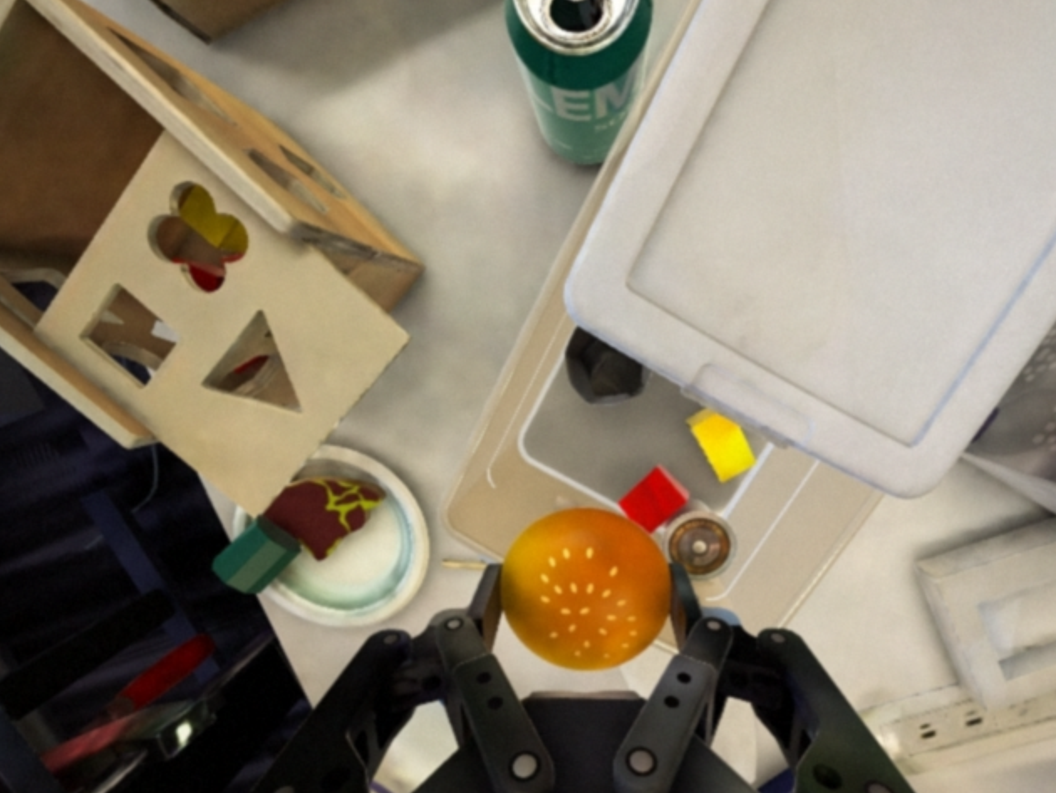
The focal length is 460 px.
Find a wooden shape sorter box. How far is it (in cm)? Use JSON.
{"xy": [62, 101], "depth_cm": 21.3}
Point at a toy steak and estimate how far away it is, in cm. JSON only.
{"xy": [310, 508], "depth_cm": 35.5}
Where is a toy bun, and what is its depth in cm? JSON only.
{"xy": [575, 599], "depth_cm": 17.6}
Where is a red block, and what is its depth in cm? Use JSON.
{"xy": [661, 502], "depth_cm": 32.2}
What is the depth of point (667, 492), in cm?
32.2
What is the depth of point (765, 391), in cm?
21.0
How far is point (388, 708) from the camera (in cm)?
14.0
